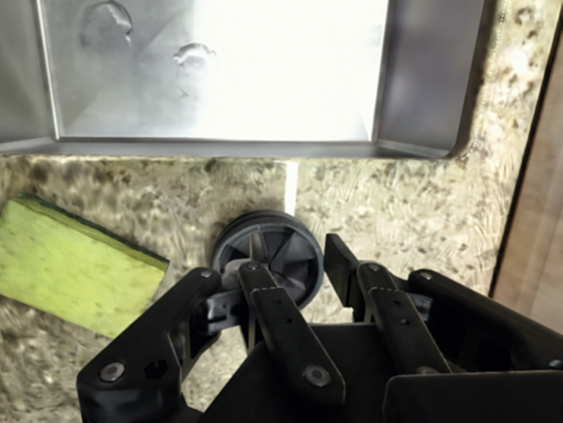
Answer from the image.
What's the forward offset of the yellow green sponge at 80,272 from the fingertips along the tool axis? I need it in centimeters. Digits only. 4
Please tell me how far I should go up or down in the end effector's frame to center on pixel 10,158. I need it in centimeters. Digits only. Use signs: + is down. -4
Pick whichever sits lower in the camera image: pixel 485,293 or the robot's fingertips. Pixel 485,293.
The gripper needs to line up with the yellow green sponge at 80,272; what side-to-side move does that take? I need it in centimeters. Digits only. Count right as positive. -14
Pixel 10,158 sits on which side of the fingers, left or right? left
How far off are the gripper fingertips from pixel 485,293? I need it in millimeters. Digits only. 212
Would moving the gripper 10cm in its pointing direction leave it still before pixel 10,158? No.
